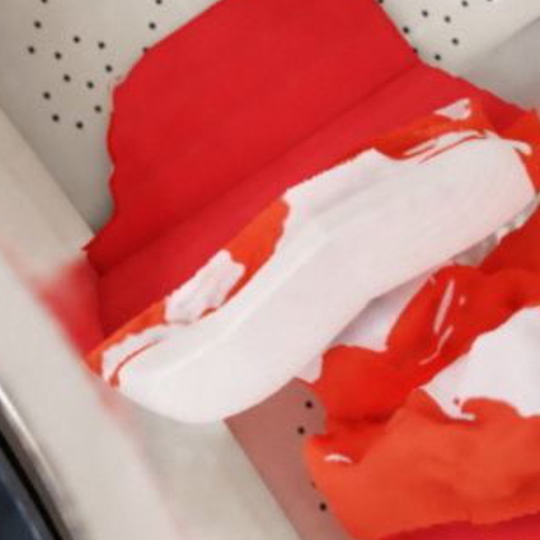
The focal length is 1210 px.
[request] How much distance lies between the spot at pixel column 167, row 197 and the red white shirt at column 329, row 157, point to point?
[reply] Roughly 71 mm
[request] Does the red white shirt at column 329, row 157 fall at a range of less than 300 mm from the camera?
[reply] No
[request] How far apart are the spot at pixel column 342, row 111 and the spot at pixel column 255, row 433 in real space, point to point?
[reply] Roughly 132 mm
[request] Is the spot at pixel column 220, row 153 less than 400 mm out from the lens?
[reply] No
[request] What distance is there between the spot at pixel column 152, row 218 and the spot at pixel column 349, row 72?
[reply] Roughly 99 mm
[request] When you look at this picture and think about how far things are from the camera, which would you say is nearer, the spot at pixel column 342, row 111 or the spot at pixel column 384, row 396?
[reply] The spot at pixel column 384, row 396
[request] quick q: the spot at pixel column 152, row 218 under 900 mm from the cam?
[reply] Yes
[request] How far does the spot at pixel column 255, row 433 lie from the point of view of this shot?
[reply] Roughly 466 mm
